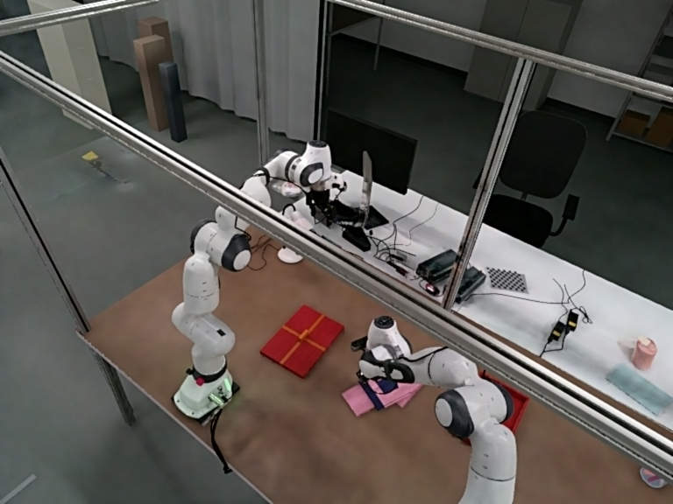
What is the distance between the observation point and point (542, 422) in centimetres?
189.7

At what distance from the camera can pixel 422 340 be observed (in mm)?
2156

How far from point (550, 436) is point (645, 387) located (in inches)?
21.48

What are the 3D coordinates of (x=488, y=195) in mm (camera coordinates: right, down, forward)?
(582, -216, 1849)

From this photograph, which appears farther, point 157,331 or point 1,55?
point 157,331

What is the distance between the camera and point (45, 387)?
8.645ft

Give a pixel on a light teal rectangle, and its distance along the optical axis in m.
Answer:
(633,379), 2.080 m

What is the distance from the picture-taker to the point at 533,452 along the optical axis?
1.799 meters

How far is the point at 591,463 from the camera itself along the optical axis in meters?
1.786

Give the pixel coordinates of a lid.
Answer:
(316, 332)

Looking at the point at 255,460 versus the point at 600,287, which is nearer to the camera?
the point at 255,460

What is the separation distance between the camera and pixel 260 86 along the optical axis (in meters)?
2.228

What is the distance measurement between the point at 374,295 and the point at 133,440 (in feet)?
7.410

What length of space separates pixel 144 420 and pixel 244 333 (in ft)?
2.989

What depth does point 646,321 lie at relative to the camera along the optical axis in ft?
7.709

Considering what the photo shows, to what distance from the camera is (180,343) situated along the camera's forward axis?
80.60 inches

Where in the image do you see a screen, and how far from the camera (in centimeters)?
[381, 146], 241.3 centimeters

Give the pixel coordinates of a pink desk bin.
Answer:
[647, 345]

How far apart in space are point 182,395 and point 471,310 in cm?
135.4

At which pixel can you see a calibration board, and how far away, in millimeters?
[516,282], 2485 millimeters

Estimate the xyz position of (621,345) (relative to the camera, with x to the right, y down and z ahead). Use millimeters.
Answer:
(1314, 430, 2226)

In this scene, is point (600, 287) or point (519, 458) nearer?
point (519, 458)
